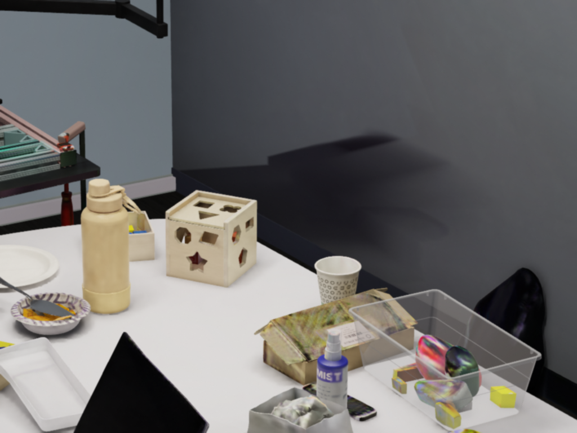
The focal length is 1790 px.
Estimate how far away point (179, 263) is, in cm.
363.6
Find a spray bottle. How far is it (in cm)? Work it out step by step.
Pixel: (328, 362)
Opposite edges: (317, 367), (347, 368)
Size in the image = √((347 - 317)² + (368 - 367)²) = 30 px
True size ≈ 5.0 cm
Depth = focal length × true size / size in the image = 1790 × 5.0 / 30 = 298.3 cm
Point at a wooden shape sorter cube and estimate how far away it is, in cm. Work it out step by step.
Pixel: (215, 214)
Opposite edges: (165, 238), (256, 238)
Size in the image = 256 - 165 = 91 px
True size ≈ 19.4 cm
Depth = focal length × true size / size in the image = 1790 × 19.4 / 91 = 381.6 cm
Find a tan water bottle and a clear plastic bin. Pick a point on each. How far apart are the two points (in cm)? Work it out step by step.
Tan water bottle: pixel (109, 243), depth ≈ 342.4 cm
Clear plastic bin: pixel (383, 354), depth ≈ 318.0 cm
Difference across the image ≈ 54.5 cm
Depth difference = 342.4 - 318.0 = 24.4 cm
Total distance = √(difference across the image² + depth difference²) = √(54.5² + 24.4²) = 59.7 cm
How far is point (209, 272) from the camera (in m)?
3.614
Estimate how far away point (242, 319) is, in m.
3.469
